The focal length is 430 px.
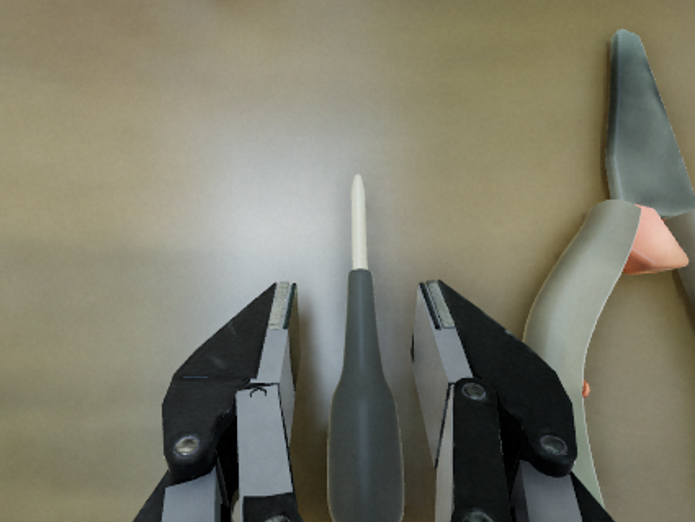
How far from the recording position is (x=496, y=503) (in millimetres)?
65

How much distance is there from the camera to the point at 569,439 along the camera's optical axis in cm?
7.6

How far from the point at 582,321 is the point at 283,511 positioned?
0.102 meters

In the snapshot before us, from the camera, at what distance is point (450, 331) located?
4.00 inches

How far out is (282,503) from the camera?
65mm

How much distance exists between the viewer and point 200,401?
0.268ft

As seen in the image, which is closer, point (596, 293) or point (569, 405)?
point (569, 405)

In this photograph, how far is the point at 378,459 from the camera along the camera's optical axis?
0.374 ft

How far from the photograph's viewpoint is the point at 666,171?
0.145 metres

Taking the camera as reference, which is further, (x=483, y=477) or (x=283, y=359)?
(x=283, y=359)

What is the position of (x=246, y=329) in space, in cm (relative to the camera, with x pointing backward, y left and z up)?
(-10.1, 2.4, -1.6)

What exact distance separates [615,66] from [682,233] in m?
0.063

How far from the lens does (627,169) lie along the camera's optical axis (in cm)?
14.5

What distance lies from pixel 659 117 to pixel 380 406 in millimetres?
136

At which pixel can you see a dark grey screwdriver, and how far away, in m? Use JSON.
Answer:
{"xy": [363, 416], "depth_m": 0.117}

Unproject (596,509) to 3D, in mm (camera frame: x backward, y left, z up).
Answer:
(-70, -40, -40)

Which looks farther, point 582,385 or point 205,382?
point 582,385
